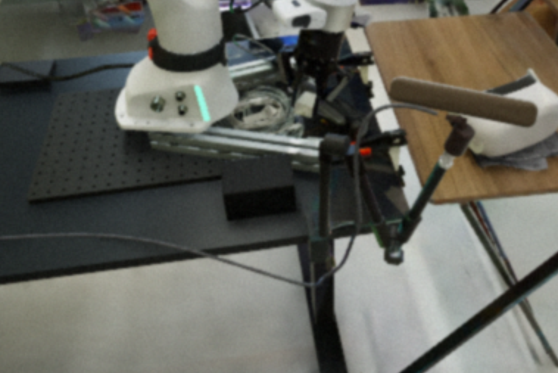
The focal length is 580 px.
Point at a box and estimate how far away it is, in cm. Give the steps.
Pixel: (251, 193)
Endpoints: (222, 191), (294, 181)
Span in the image = sqrt((294 - 222)^2 + (191 - 181)^2) = 73 px
Real span ≈ 11.4 cm
Depth = focal length * real span / span in the image = 580 * 11.4 / 73 = 90.6 cm
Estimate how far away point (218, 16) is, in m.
0.98
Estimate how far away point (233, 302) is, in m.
1.68
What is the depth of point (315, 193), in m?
1.00
